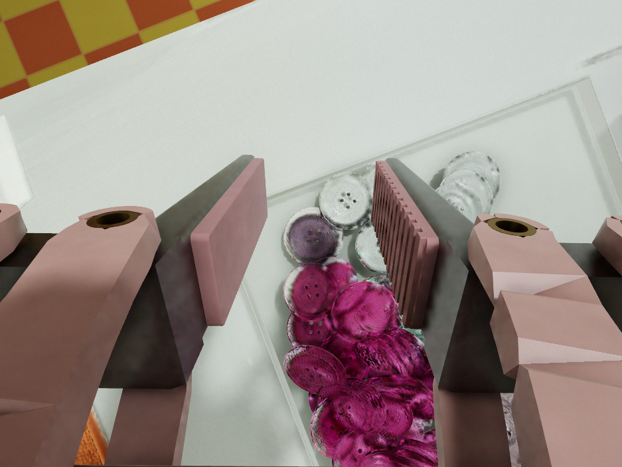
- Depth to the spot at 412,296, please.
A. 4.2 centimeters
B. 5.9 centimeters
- B
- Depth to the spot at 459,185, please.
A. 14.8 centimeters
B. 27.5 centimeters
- A
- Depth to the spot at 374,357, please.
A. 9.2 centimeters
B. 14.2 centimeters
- B
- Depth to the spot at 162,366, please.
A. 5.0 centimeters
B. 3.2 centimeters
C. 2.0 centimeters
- A
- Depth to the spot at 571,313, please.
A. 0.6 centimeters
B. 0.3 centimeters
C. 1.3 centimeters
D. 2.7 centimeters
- D
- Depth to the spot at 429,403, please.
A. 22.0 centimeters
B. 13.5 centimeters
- B
